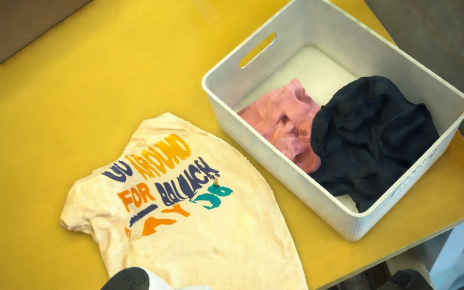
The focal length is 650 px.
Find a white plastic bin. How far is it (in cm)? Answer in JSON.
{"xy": [296, 50], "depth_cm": 134.4}
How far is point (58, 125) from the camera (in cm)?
134.6
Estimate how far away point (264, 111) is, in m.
1.245
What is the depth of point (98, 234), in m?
1.199
